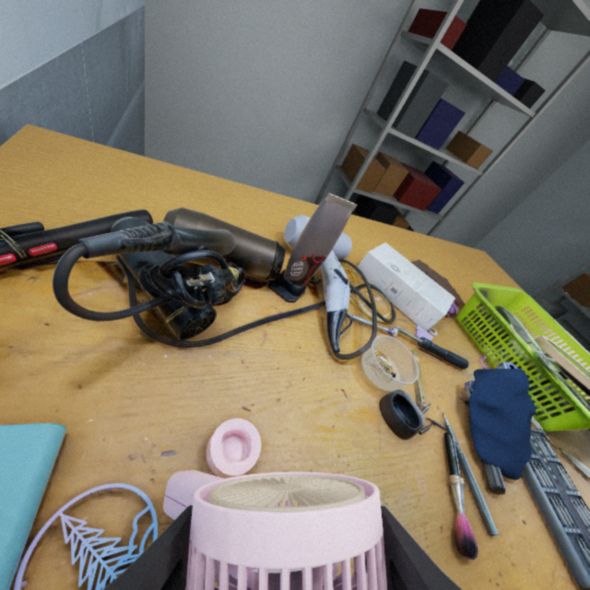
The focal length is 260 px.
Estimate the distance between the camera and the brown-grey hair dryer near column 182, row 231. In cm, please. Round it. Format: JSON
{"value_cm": 21}
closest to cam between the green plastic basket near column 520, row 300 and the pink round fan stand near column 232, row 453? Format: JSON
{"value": "pink round fan stand"}
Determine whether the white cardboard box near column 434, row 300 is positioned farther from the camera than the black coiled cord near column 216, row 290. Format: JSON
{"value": true}
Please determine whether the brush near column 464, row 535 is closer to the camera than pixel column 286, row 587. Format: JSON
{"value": false}
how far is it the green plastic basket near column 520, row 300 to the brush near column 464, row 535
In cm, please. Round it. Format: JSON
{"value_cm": 50}
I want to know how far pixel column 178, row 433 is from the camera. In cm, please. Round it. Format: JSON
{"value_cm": 22}
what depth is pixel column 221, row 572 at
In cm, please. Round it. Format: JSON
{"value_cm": 7}
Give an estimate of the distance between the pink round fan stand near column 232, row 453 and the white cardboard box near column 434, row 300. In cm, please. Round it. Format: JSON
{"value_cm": 38}
